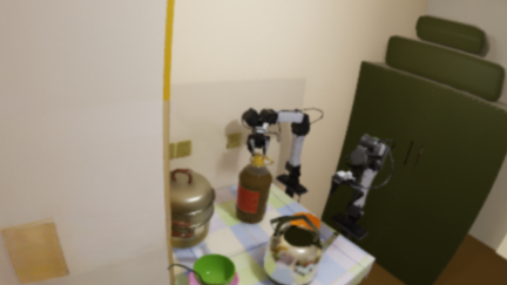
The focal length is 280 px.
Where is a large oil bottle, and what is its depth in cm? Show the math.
Position in the image: (244, 208)
Edge pixels: (238, 186), (269, 190)
Size in pixels = sqrt((269 - 238)^2 + (190 - 186)^2) = 31 px
Physical size: about 14.5 cm
Depth = focal length * physical size / size in pixels = 280 * 14.5 / 31 = 131.0 cm
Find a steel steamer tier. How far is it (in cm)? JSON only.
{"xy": [188, 218], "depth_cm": 103.9}
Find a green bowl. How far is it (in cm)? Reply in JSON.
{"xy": [216, 273], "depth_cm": 96.6}
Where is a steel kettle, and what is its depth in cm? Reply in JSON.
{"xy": [296, 260], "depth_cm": 89.6}
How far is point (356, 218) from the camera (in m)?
1.274
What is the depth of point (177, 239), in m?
1.072
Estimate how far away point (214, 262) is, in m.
0.983
